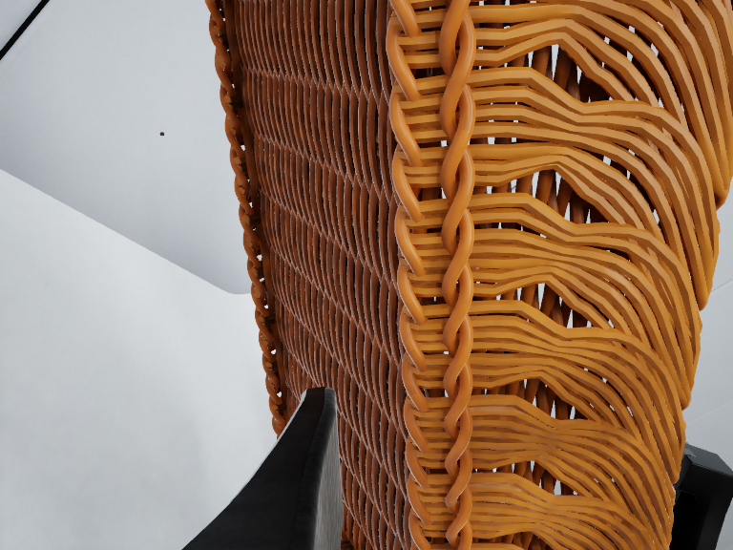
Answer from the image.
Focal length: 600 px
The point at (346, 525): left or right of the hand? Use a full sentence.
To center on the point at (346, 525), the arm must translate left.
What movement along the gripper's own three axes takes its tips to the point at (345, 113)? Use a full sentence.
In the end effector's own frame, reaching the point at (345, 113) takes a move of 4.7 centimetres to the left, 5.1 centimetres up and 5.8 centimetres forward.
Euclidean distance, fingertips → the point at (500, 20)? Use a full sentence.
The distance from the fingertips to the point at (500, 20) is 7.6 centimetres.
Q: Based on the wrist camera image, which vertical direction must the end effector shift to point directly at the point at (346, 525)? Use a full sentence.
Per the wrist feed, pointing the jaws at the point at (346, 525) needs a move down.
